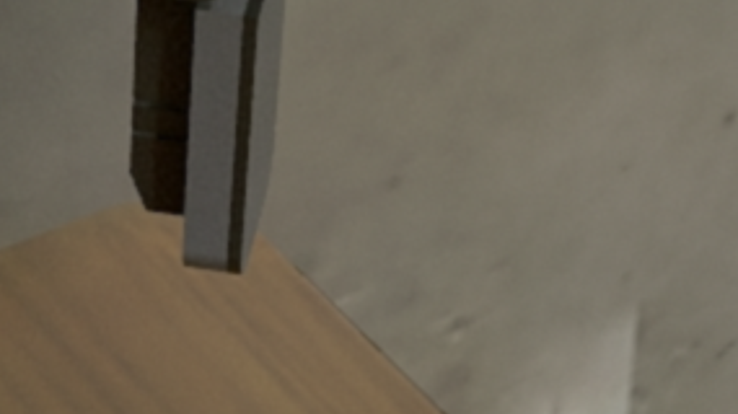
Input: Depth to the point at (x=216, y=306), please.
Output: 29.6in
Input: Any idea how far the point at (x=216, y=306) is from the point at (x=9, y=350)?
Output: 2.1in
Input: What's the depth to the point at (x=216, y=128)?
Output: 12.9in
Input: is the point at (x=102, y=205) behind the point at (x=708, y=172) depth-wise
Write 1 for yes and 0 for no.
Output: 0
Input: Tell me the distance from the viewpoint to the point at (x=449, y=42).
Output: 32.4in
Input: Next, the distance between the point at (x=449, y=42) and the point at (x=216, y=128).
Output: 19.7in
